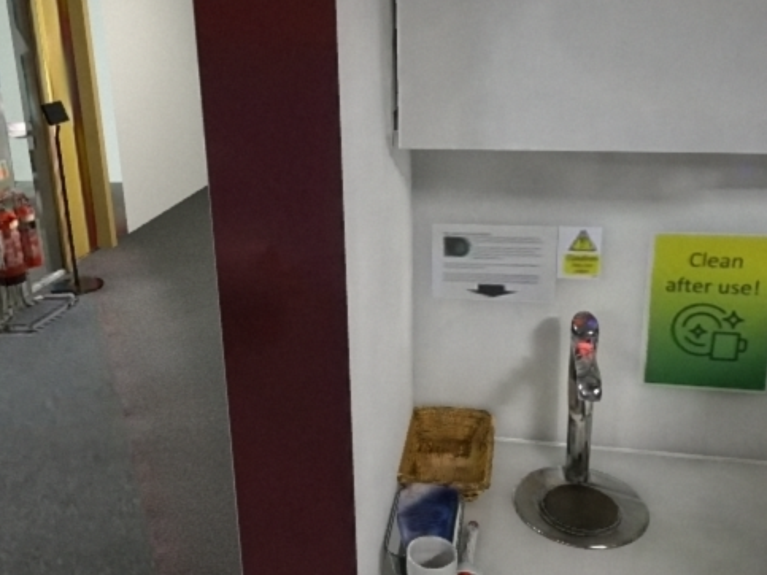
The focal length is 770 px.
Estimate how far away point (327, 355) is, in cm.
88.7
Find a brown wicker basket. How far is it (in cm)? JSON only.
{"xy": [450, 437], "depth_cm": 150.9}
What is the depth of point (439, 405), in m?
1.521
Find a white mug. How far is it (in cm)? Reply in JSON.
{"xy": [440, 563], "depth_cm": 109.9}
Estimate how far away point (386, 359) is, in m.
1.167
